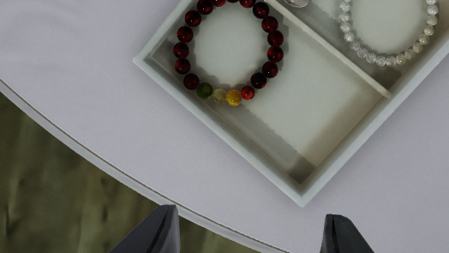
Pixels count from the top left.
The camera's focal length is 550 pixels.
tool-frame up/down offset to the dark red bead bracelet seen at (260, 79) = 3.5 inches down
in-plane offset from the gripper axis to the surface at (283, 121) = 0.4 inches right, 4.6 inches down
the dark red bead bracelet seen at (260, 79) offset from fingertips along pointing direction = 8.8 inches
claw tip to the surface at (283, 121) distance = 9.9 inches
